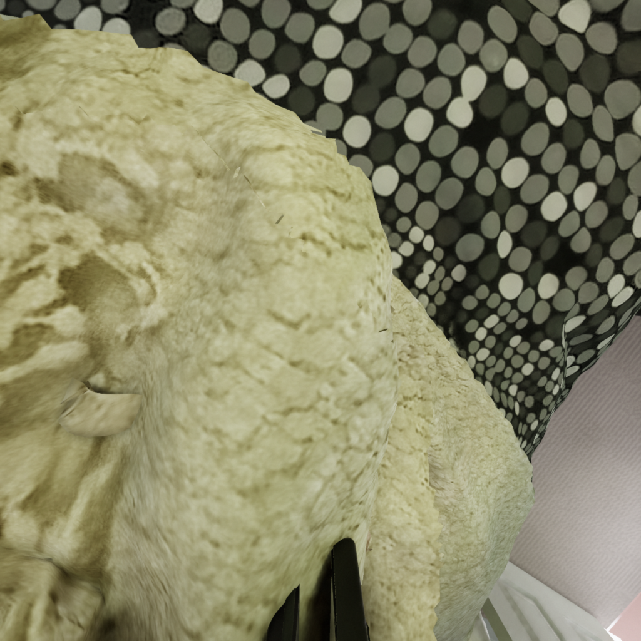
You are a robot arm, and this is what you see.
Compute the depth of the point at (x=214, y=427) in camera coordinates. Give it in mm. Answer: 64 millimeters.
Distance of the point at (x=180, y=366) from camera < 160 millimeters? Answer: Yep.
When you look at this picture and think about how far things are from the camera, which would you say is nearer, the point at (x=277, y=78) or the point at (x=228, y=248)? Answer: The point at (x=228, y=248).
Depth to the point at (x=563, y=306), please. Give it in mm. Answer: 272 millimeters.
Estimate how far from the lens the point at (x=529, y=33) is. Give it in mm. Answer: 234 millimeters.
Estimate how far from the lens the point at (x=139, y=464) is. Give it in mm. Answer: 81 millimeters.
